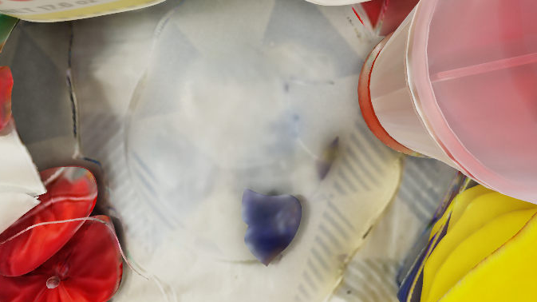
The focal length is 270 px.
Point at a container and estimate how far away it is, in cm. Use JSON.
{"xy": [440, 142], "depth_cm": 8.3}
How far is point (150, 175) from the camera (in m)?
0.166
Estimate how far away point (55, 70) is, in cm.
16.5
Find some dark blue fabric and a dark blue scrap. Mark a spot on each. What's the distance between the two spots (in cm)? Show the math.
Dark blue fabric: pixel (413, 296), depth ≈ 15.8 cm
Dark blue scrap: pixel (286, 210), depth ≈ 16.0 cm
Gap across the image ≈ 8.8 cm
Depth gap = 16.0 - 15.8 = 0.2 cm
Total distance = sqrt(gap across the image^2 + depth gap^2) = sqrt(8.8^2 + 0.2^2) = 8.8 cm
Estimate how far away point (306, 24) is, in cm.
16.1
